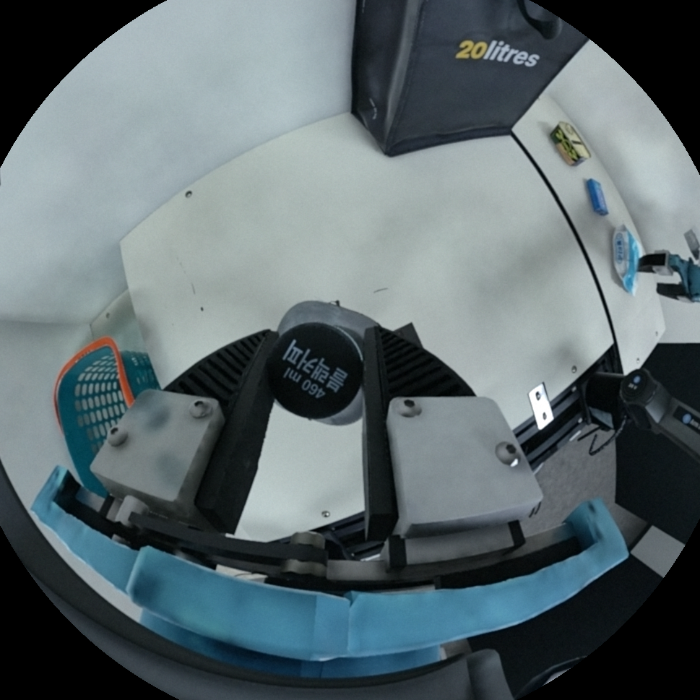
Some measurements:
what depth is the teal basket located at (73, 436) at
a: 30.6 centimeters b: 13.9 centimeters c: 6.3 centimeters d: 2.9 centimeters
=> a: 30.6 centimeters
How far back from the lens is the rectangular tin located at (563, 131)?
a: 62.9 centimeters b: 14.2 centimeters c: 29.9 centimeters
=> c: 29.9 centimeters
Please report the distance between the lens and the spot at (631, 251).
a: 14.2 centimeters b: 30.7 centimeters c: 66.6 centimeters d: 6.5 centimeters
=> b: 30.7 centimeters
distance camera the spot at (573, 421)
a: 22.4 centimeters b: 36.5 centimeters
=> b: 36.5 centimeters
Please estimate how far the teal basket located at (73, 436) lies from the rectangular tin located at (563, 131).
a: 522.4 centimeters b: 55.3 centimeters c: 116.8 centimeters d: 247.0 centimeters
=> c: 116.8 centimeters
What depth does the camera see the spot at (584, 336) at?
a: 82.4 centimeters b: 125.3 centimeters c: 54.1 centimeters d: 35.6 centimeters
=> d: 35.6 centimeters
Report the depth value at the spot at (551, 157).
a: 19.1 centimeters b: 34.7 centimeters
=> b: 34.7 centimeters
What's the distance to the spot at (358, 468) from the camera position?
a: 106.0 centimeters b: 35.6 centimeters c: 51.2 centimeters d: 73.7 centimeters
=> b: 35.6 centimeters
